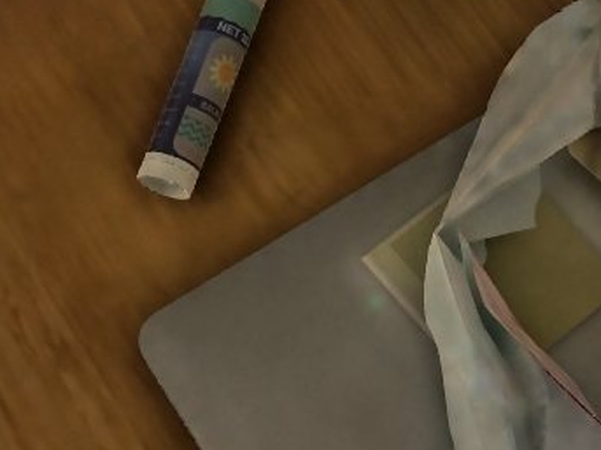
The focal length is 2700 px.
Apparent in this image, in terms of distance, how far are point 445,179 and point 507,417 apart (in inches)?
4.35

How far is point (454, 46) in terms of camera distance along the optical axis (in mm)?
1009

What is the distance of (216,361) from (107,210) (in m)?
0.079

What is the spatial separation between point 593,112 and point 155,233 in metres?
0.171

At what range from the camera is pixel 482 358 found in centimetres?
90.3

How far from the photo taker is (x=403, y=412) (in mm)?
945

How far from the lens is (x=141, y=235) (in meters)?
0.993

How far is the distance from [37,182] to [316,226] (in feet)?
0.357

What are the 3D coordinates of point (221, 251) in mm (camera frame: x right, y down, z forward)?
(-29, 10, 989)

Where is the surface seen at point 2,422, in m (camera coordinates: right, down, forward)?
(-0.107, 0.071, 0.973)

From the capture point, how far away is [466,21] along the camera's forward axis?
1012 mm

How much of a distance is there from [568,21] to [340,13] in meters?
0.094

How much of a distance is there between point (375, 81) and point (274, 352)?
0.384 feet

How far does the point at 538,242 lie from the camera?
96.2cm

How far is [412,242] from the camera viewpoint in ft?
3.169

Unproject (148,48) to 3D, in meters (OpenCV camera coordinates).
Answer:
(-0.058, -0.067, 1.018)

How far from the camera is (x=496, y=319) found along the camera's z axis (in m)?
0.923

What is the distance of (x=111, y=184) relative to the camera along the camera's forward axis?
3.282ft
